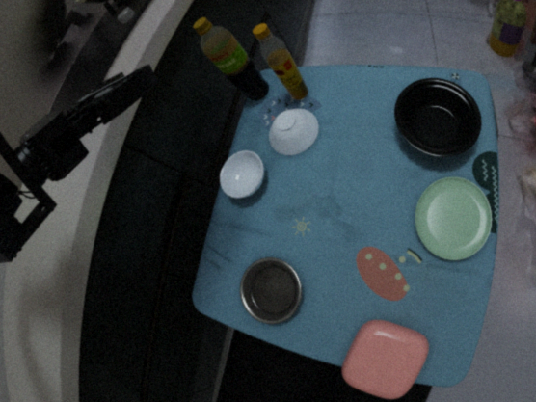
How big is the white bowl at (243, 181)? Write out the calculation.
Actual span ≈ 9.8 cm
Opposite edges: (224, 192), (259, 157)
Span in the image = √((259 − 224)² + (192 − 157)²) = 49 px
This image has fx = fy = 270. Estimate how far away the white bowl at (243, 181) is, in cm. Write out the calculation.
Distance from the camera = focal length × actual span / span in the image = 270 × 9.8 / 49 = 54.0 cm
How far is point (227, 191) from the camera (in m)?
0.542
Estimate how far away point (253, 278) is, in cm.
49.4
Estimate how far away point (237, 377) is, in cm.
63.8
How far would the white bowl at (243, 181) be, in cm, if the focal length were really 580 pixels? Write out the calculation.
Distance from the camera = focal length × actual span / span in the image = 580 × 9.8 / 49 = 116.0 cm
